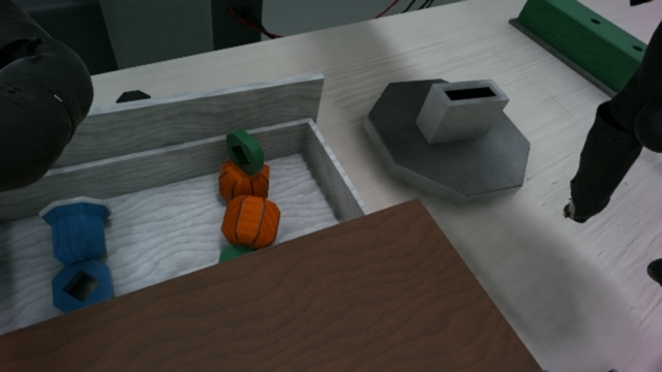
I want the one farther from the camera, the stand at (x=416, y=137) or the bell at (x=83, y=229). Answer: The stand.
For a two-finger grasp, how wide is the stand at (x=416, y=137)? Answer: 9.7 cm.
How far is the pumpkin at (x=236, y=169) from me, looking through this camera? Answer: 23.7 cm.
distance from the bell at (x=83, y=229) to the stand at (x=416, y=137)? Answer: 23.9 cm.
